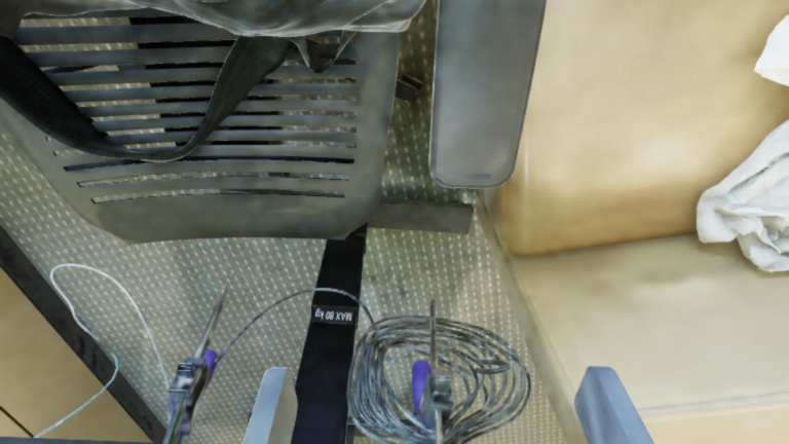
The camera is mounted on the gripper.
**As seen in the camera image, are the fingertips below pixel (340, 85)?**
Yes

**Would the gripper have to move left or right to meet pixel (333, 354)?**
Left

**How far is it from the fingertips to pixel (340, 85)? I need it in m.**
0.364 m

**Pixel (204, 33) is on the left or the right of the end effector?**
Left

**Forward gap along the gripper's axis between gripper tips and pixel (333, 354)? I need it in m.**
0.259 m

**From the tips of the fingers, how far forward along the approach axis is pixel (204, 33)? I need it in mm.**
388 mm

